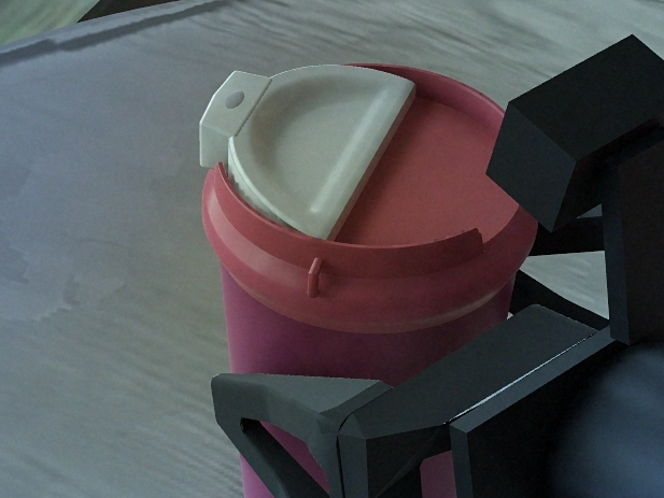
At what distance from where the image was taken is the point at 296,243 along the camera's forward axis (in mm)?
714

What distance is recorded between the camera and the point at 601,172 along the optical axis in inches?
25.86

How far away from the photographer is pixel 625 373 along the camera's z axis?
690mm

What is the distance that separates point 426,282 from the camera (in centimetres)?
71.7

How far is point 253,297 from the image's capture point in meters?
0.737

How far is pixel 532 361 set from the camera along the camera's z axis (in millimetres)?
695

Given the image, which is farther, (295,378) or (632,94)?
(295,378)

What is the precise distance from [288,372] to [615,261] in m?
0.114

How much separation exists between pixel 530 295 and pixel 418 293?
0.080m

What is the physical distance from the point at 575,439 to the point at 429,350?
62 mm

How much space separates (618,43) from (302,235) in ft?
0.313

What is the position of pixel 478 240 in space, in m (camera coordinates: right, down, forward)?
(0.037, -0.002, 0.720)

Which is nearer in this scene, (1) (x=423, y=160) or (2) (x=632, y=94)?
(2) (x=632, y=94)

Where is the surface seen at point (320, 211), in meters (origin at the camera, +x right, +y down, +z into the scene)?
(-0.003, -0.009, 0.723)

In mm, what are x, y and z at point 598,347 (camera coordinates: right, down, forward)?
(64, 24, 693)

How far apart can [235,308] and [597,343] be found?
105mm

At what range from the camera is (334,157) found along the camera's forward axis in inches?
29.21

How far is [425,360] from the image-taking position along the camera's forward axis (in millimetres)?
738

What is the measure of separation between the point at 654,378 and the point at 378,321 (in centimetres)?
7.4

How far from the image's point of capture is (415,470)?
27.36 inches
